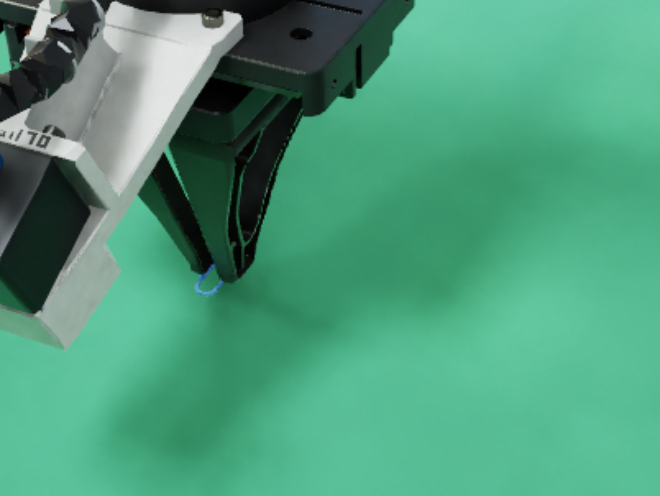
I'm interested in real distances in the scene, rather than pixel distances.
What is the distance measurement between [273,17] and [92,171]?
0.072 meters

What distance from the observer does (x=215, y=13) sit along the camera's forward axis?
0.364 m

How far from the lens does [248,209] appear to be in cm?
44.5

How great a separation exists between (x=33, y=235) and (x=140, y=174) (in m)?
0.036

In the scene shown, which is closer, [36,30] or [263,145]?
[36,30]

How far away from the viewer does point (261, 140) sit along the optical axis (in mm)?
437

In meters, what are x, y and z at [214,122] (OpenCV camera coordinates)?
(-0.029, -0.032, 0.376)

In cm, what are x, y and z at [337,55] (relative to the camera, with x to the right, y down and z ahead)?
(0.2, -4.7, 36.3)

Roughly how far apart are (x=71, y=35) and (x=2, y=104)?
0.093 ft

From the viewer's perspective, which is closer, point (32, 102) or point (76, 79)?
point (32, 102)

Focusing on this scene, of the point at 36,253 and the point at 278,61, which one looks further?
the point at 278,61

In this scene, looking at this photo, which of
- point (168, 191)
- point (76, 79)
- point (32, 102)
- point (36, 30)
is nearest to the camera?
point (32, 102)

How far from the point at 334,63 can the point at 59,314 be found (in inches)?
3.53

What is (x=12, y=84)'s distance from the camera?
0.314 m

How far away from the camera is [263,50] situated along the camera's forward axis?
36.4 centimetres

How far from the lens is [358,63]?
0.379m

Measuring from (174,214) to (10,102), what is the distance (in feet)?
0.381

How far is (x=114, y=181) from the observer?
13.69 inches

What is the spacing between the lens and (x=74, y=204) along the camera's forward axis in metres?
0.337

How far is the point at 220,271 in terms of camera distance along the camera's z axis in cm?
44.5

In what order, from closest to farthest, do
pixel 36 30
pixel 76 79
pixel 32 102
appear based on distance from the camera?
1. pixel 32 102
2. pixel 76 79
3. pixel 36 30

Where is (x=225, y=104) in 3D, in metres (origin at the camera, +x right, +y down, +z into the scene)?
(-0.027, -0.037, 0.378)
